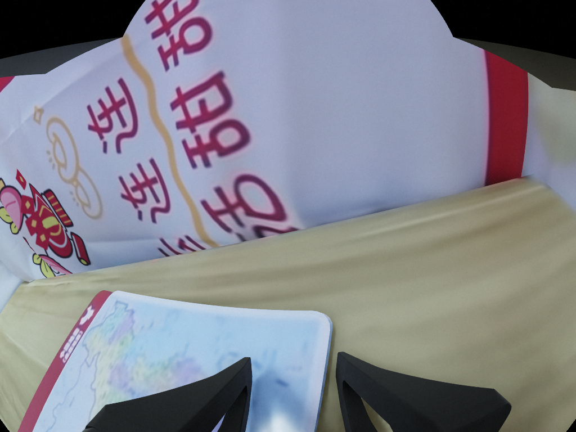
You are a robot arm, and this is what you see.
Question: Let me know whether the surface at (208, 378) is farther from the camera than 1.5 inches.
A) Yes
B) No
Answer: A) Yes

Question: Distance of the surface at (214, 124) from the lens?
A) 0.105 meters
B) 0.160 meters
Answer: B) 0.160 meters

